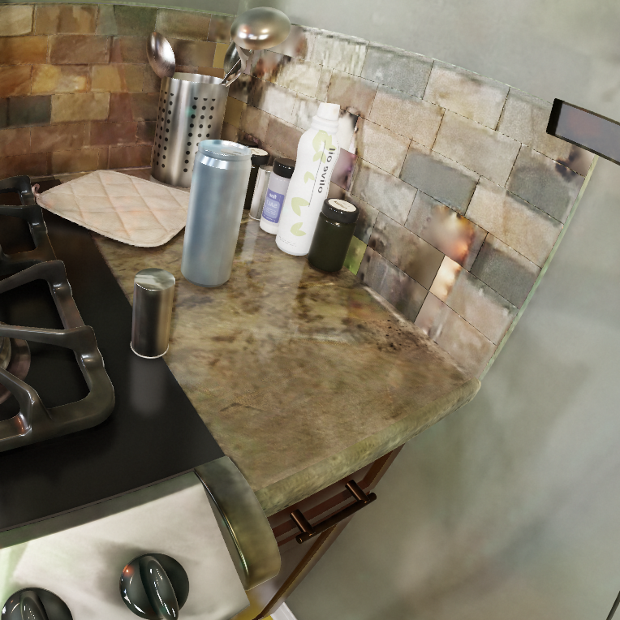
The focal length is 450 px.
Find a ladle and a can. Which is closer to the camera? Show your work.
Ladle: pixel (256, 35), depth ≈ 52.0 cm
Can: pixel (221, 206), depth ≈ 43.7 cm
Comparison: 43.7 < 52.0
Closer to the camera: can
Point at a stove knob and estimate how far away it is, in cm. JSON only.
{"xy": [163, 583], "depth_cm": 23.5}
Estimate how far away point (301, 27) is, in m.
0.558
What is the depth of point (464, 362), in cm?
46.7
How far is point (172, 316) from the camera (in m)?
0.449
